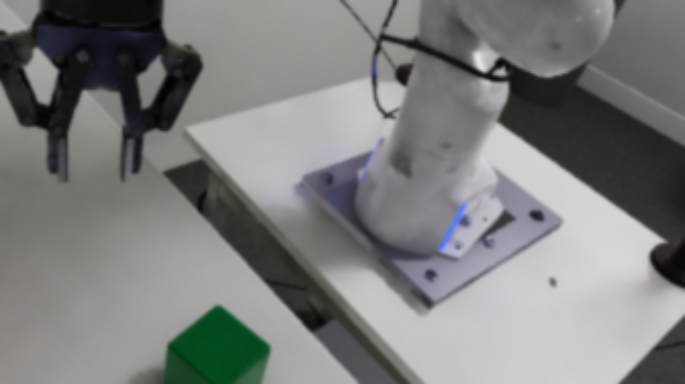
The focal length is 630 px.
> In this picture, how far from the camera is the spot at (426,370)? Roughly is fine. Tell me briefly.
The spot at (426,370) sits 0.70 metres from the camera.
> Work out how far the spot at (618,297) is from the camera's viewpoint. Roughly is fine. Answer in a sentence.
The picture puts the spot at (618,297) at a depth of 0.87 metres.
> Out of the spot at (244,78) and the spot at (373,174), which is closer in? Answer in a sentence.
The spot at (244,78) and the spot at (373,174) differ in depth, and the closer of them is the spot at (373,174).
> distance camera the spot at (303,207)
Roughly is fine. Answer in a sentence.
The picture puts the spot at (303,207) at a depth of 0.84 metres.
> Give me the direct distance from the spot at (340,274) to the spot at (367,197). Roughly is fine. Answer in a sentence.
The real-world distance between the spot at (340,274) and the spot at (367,197) is approximately 0.11 metres.
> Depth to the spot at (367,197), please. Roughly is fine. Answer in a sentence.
In camera coordinates, the spot at (367,197) has a depth of 0.82 metres.
